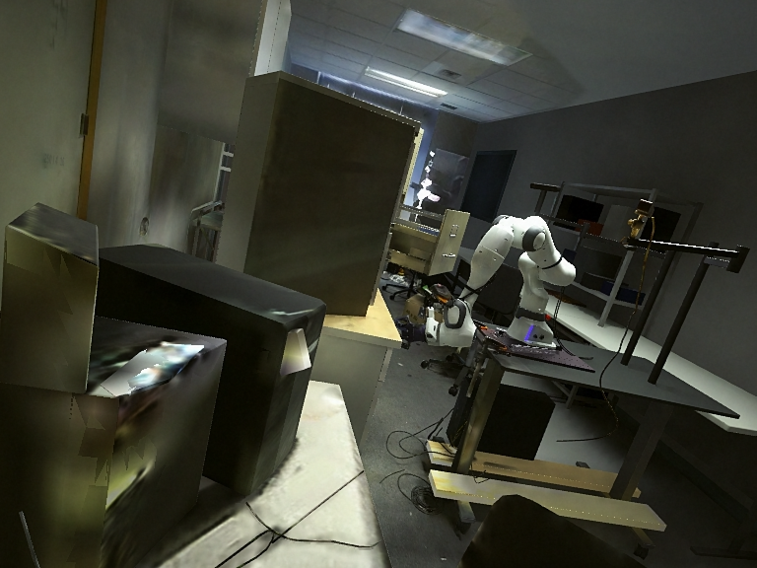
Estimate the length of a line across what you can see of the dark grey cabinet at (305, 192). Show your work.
True span ≈ 57.2 cm
Edges: (230, 173), (396, 216)
Span in the image = √((396 - 230)² + (216 - 173)²) = 171 px
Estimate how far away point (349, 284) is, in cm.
145.6
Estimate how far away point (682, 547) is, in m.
2.183
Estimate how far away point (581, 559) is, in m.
0.521
